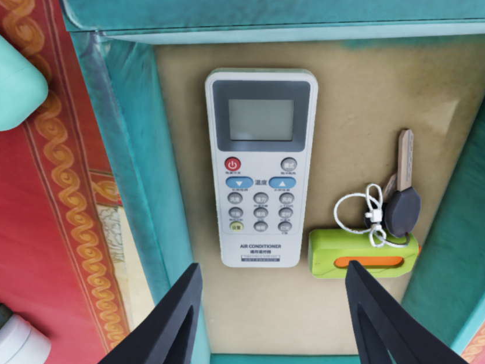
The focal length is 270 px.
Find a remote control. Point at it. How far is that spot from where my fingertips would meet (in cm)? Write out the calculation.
Where the fingertips would meet: pixel (273, 272), depth: about 11.3 cm
Remote control: pixel (274, 184), depth: about 15.1 cm
Forward = object depth - fingertip depth = 15.1 - 11.3 = 3.8 cm
Right of the fingertips: about 0.2 cm
Down from the fingertips: about -3.3 cm
Total distance = sqrt(forward^2 + right^2 + down^2) = sqrt(3.8^2 + 0.2^2 + (-3.3)^2) = 5.0 cm
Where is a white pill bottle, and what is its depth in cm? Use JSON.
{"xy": [37, 347], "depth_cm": 23.7}
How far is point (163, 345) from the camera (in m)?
0.075
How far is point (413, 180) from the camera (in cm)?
17.1
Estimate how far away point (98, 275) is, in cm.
21.8
